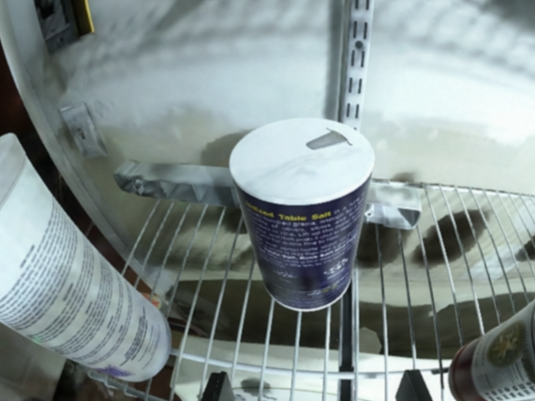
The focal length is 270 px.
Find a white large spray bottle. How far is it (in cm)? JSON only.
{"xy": [36, 274], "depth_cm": 7.6}
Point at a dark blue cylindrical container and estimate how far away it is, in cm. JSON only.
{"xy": [329, 161], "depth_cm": 14.6}
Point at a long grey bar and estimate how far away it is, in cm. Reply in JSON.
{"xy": [198, 188], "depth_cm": 30.9}
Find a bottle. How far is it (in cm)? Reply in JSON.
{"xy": [524, 361], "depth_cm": 9.6}
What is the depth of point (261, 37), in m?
0.242
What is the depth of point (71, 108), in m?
0.291
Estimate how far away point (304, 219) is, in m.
0.135
